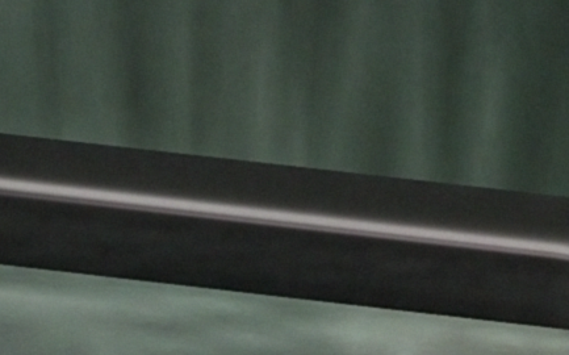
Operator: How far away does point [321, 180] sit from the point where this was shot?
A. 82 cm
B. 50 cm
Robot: B. 50 cm
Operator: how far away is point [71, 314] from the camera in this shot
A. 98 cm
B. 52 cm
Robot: B. 52 cm
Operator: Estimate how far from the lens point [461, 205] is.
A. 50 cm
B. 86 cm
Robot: A. 50 cm
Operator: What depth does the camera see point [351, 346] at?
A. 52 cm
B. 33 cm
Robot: A. 52 cm
